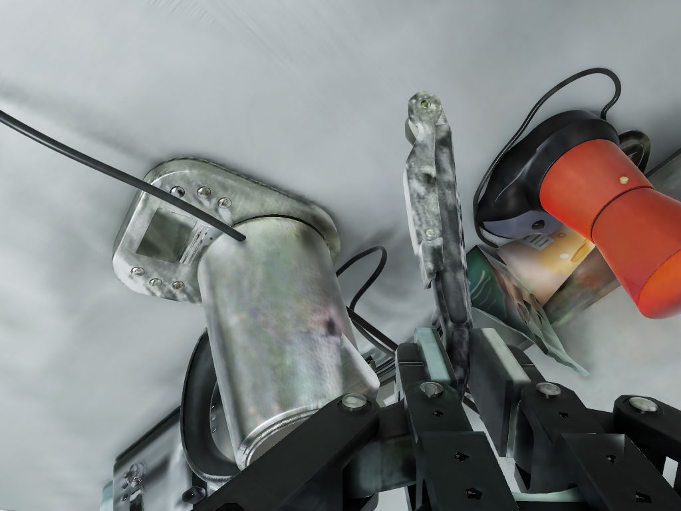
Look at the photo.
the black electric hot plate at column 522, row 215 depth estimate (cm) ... 61
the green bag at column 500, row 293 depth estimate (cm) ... 60
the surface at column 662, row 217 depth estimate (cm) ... 44
